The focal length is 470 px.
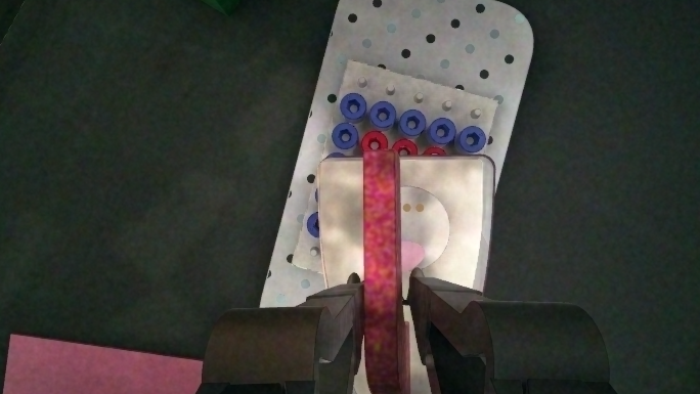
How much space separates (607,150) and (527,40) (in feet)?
0.285

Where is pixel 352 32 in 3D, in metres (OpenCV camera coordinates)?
(0.002, -0.092, 0.262)

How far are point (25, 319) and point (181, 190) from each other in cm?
12.8

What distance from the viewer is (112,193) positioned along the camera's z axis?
29.6cm

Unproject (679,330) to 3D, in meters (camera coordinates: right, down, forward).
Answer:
(0.201, 0.081, 0.280)

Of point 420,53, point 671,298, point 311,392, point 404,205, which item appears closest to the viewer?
point 311,392

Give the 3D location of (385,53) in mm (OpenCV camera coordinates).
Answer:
(20, -80, 261)

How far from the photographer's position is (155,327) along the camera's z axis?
0.967 ft

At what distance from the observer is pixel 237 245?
29.2 centimetres

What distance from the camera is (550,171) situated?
0.283 m

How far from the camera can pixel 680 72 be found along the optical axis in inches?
11.01

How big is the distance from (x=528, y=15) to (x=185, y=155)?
228mm

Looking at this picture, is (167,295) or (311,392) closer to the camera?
(311,392)

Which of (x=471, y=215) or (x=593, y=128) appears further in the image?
(x=593, y=128)

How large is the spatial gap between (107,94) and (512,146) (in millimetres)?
253

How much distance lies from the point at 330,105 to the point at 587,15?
0.555 feet

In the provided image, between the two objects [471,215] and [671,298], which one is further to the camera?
[671,298]

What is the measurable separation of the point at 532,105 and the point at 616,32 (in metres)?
0.068

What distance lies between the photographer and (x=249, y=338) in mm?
81

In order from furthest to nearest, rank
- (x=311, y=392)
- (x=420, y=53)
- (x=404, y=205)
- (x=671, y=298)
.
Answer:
(x=671, y=298) > (x=420, y=53) > (x=404, y=205) > (x=311, y=392)

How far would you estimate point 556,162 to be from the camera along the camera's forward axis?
28.3 centimetres

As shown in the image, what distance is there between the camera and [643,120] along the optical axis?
281mm

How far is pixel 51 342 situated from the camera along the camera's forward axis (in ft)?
0.967
